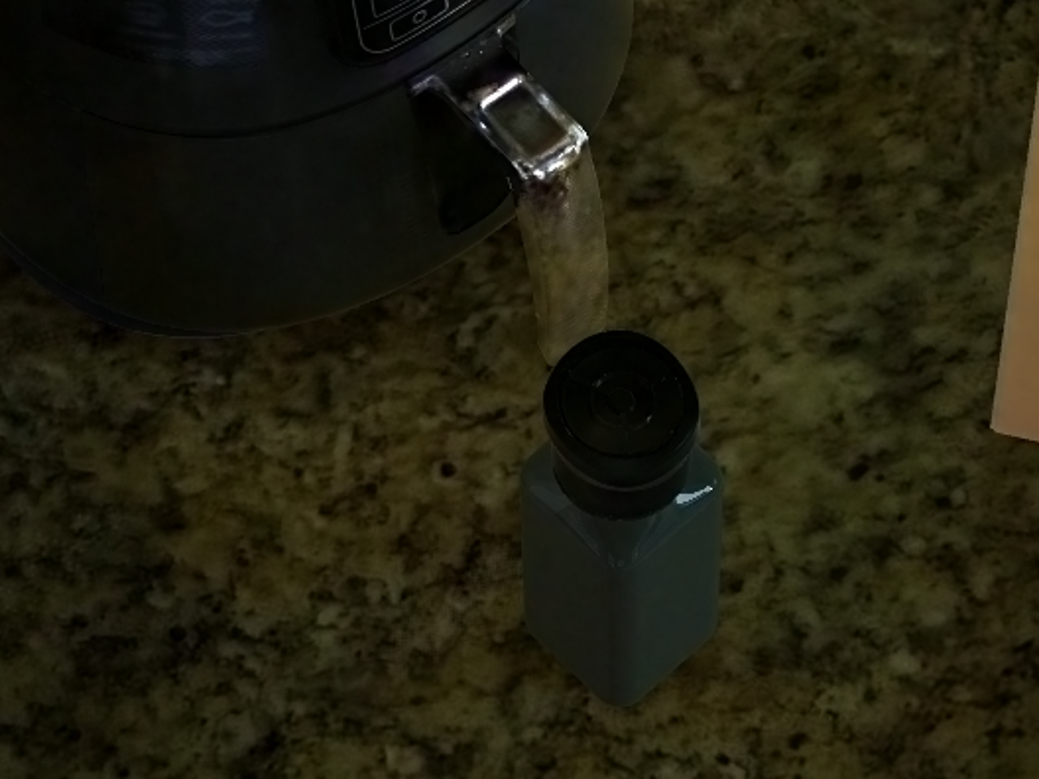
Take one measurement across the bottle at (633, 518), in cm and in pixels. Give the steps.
Physical size ≈ 7.1 cm
Endpoints: (521, 518), (722, 518)
Size in the image = 722 - 521 = 201 px
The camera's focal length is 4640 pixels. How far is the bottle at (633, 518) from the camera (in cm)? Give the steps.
Distance = focal length * physical size / size in the image = 4640 * 7.1 / 201 = 163.9 cm
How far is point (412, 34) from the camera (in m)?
1.619
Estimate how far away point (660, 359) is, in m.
1.585
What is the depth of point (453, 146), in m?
1.710
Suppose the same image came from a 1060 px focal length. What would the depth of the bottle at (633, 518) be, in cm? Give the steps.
Distance = focal length * physical size / size in the image = 1060 * 7.1 / 201 = 37.4 cm
